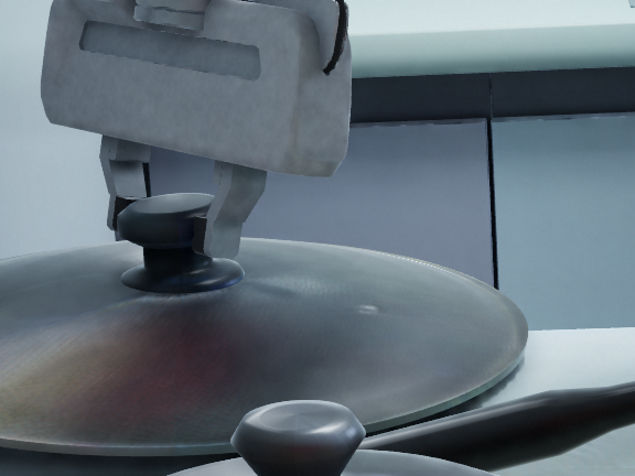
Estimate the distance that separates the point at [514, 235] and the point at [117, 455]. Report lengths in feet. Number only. 3.8
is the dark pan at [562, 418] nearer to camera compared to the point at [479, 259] Yes
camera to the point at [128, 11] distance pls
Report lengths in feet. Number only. 3.8
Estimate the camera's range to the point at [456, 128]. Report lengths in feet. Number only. 7.0
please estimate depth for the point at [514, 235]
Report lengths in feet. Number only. 7.0
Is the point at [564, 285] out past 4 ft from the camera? Yes
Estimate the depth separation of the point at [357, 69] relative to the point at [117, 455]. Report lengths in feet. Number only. 3.5
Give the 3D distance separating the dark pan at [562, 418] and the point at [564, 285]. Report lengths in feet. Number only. 4.2
